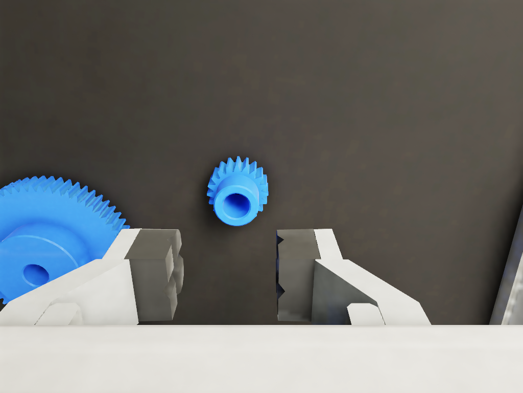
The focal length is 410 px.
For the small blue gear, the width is two centimetres.
